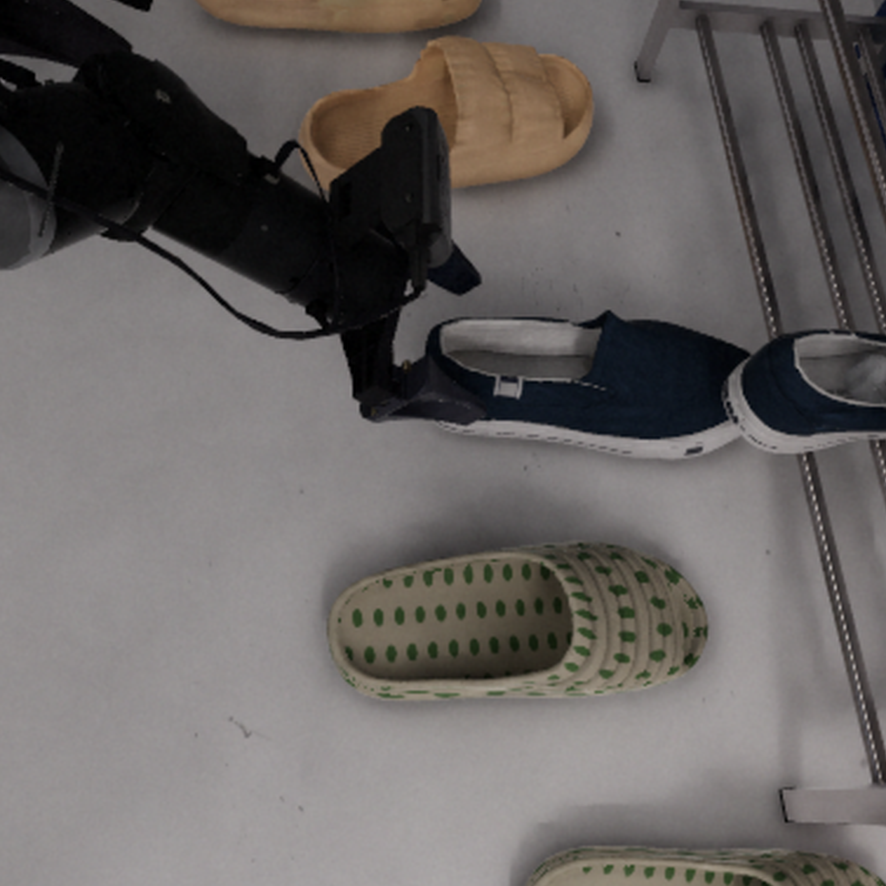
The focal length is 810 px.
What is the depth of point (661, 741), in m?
0.553
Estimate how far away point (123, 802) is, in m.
0.476
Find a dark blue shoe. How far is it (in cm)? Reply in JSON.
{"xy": [786, 372], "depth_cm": 48.9}
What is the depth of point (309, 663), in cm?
52.2
